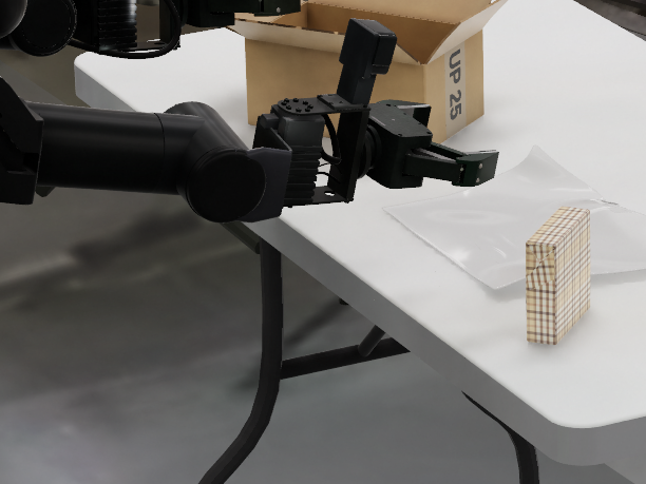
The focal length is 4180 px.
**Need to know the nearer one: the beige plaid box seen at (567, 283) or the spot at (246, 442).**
the beige plaid box seen at (567, 283)

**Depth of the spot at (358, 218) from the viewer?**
4.25 meters

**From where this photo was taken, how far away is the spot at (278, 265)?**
4.79 meters

